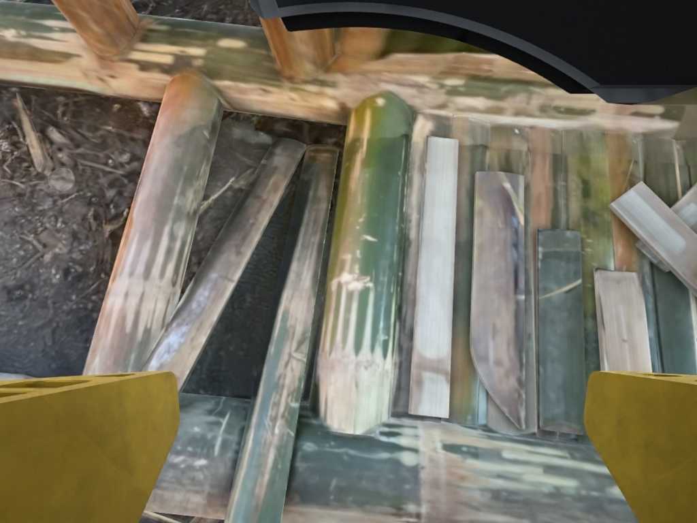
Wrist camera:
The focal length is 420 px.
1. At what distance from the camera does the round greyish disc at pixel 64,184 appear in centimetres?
59.6 centimeters
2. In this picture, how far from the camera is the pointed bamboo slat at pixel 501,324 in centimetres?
44.2 centimeters
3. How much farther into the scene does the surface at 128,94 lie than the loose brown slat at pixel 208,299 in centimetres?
11.8 centimeters
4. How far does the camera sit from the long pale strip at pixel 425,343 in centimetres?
43.8 centimeters
